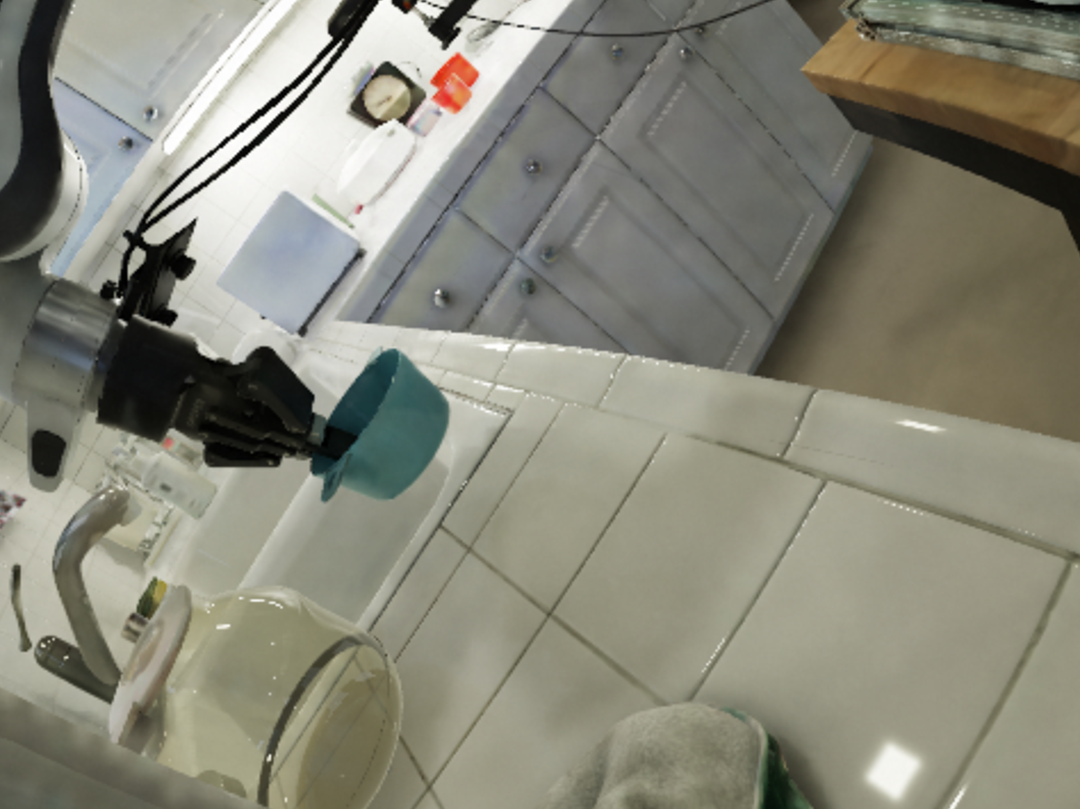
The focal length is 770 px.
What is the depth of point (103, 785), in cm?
22.3
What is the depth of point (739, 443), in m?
0.33
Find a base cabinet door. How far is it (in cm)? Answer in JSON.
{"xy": [759, 208], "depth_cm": 154.7}
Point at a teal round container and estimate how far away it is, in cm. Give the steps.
Position in the image: (381, 411)
Edge pixels: (346, 489), (423, 374)
Span in pixels = sqrt((423 - 346)^2 + (489 - 374)^2) = 138 px
Physical span ≈ 8.6 cm
Distance = focal length * physical span / span in pixels = 770 * 8.6 / 138 = 48.0 cm
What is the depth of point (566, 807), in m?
0.27
